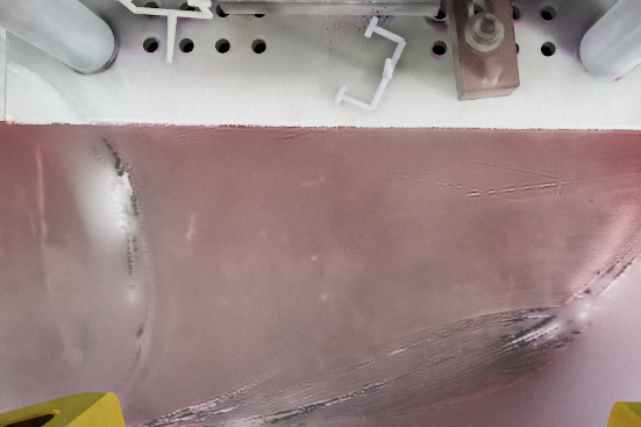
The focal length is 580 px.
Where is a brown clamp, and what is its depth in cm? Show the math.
Position in the image: (483, 55)
Edges: (452, 51), (515, 44)
Apparent size = √((515 - 452)² + (51 - 44)²) = 63 px
True size ≈ 4.1 cm
Depth = focal length · true size / apparent size = 580 · 4.1 / 63 = 37.7 cm
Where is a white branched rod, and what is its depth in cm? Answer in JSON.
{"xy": [164, 12], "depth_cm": 40.0}
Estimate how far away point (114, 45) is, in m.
0.406
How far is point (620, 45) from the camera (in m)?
0.353
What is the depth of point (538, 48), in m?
0.405
